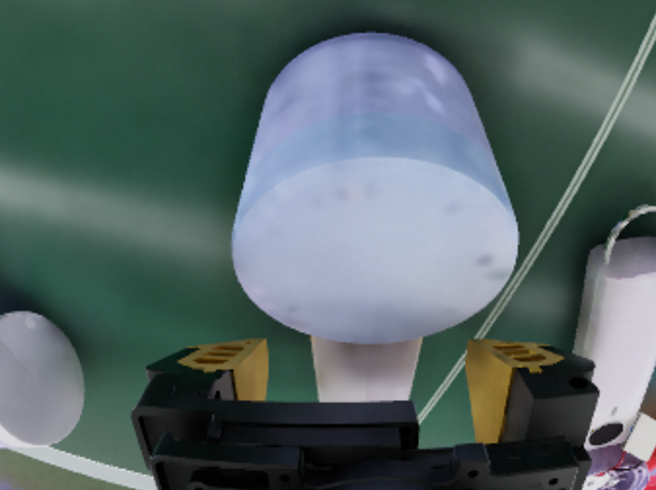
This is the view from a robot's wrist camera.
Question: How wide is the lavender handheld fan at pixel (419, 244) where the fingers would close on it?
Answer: 5.9 cm.

